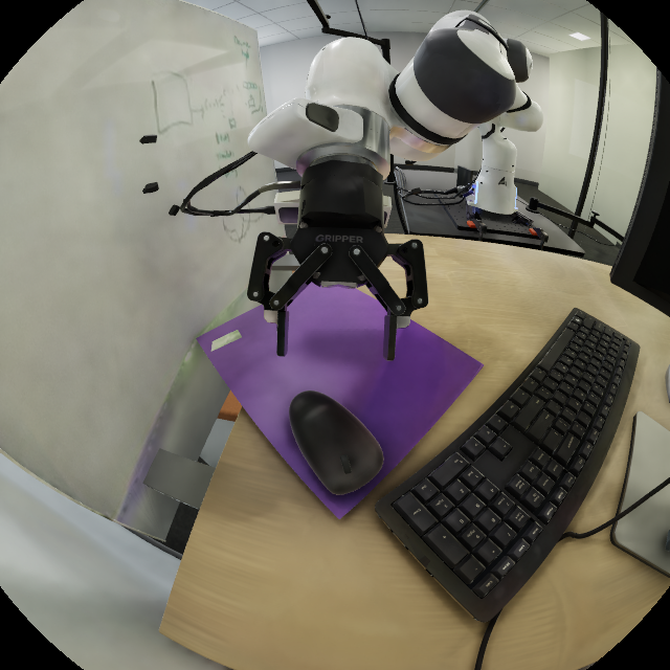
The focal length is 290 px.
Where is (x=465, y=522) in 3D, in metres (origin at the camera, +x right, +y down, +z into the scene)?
(0.100, 0.145, 0.174)

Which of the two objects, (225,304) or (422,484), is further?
(225,304)

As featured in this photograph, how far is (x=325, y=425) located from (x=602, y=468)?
1.011 ft

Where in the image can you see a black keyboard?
(476, 516)

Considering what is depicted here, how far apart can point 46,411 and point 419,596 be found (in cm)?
33.6

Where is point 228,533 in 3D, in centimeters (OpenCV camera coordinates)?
(-9.3, 17.4, 20.0)

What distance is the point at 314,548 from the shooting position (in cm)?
19.1

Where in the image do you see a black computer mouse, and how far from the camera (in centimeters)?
(332, 428), 23.6 centimeters

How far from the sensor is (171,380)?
321mm

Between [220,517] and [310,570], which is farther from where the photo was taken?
[220,517]

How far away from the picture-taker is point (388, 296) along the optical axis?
0.758 ft

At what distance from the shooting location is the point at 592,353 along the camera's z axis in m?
0.281

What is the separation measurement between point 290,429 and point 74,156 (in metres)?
0.332

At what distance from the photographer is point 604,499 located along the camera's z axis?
0.166 metres

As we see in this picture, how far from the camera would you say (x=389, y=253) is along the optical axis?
0.780 ft

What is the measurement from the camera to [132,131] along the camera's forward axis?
0.637ft

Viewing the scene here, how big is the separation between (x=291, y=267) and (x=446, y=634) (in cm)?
62.6

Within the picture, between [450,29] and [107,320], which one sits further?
[107,320]

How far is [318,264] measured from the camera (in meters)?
0.225
